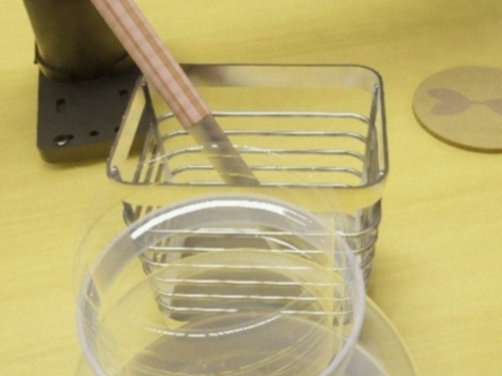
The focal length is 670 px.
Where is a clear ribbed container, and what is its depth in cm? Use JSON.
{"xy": [260, 371], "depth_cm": 8.5}
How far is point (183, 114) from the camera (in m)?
0.28
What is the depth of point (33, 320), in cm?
33.2
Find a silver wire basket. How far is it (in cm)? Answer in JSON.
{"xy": [363, 75], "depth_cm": 29.2}
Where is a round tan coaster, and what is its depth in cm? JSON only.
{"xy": [487, 119], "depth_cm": 42.1}
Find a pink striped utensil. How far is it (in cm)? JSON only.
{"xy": [154, 53], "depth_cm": 27.9}
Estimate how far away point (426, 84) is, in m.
0.45
